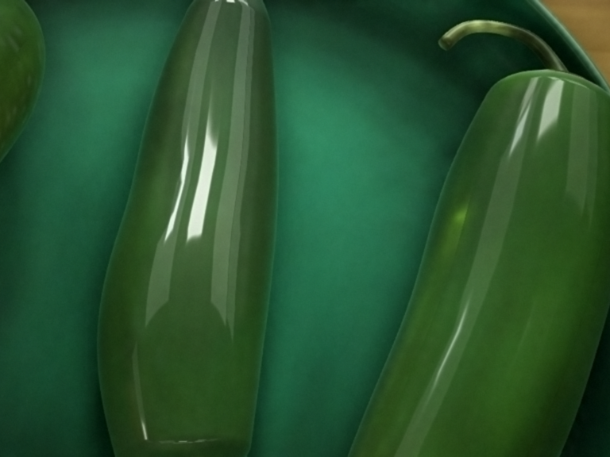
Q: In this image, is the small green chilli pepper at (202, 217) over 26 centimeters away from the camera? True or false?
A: True.
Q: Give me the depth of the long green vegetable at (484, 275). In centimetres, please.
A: 49
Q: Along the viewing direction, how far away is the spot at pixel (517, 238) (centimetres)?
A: 49
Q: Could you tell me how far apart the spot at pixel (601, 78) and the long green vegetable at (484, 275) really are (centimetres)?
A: 7
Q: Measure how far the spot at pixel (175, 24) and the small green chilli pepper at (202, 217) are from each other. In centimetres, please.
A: 7
